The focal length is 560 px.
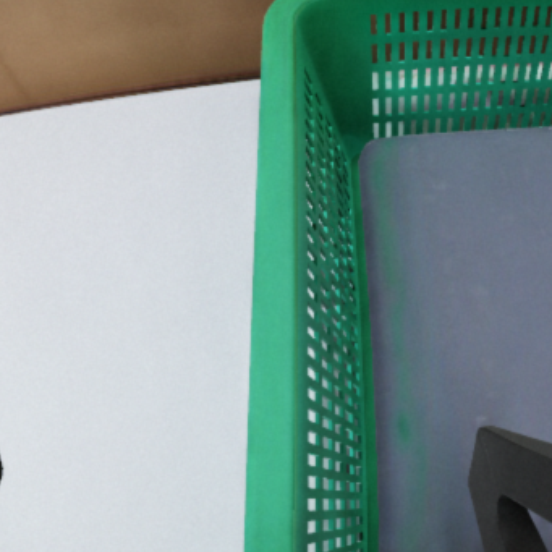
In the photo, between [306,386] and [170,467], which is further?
[170,467]

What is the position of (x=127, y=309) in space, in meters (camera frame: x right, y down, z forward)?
(-0.083, 0.020, 0.306)

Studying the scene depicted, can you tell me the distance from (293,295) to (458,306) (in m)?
0.09

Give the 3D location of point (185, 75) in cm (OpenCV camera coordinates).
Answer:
(-6.2, -13.5, 36.0)

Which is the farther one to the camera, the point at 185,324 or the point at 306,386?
the point at 185,324

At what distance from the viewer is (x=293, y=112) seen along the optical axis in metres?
0.21

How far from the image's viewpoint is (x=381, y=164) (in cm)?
26.6

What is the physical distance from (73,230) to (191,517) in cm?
18.5

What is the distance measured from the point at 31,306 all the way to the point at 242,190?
0.478 ft

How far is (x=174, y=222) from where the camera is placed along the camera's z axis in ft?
1.07

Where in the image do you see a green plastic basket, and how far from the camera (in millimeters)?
(335, 38), 255 millimeters

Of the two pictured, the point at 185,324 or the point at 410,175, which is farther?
the point at 185,324

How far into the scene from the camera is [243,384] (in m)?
0.28

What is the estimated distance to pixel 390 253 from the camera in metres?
0.25

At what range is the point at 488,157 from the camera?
0.846ft

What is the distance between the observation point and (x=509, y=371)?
0.22 meters

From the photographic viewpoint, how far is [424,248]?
0.802ft

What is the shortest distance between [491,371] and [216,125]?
22.9cm
